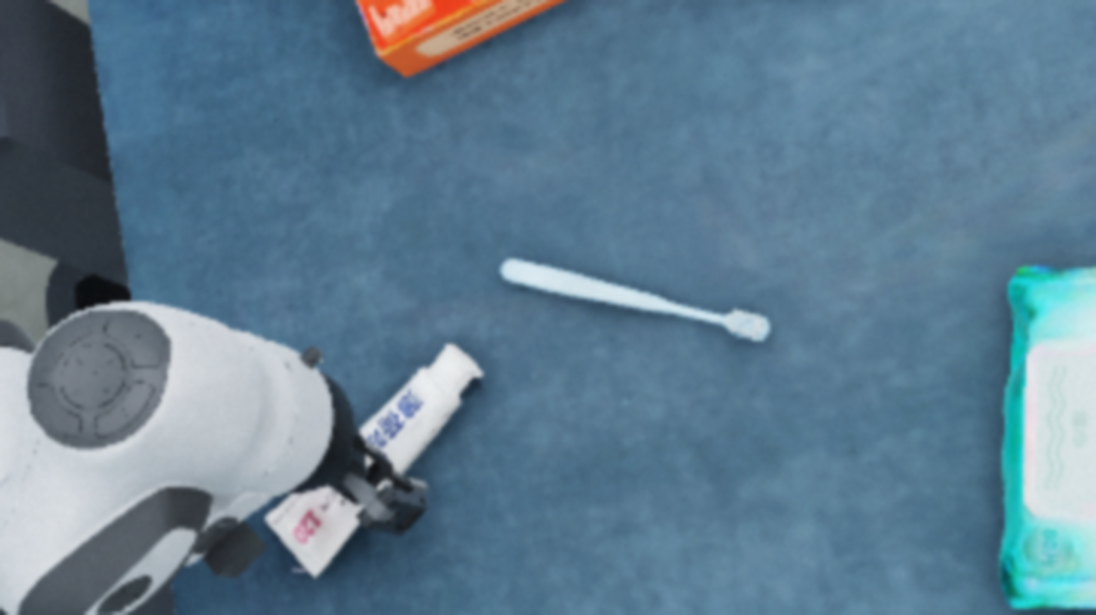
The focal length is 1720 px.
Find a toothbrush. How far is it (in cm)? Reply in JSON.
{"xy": [595, 290], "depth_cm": 112.1}
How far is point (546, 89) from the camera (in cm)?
116.5
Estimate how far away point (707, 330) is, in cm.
110.7
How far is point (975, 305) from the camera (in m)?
1.067
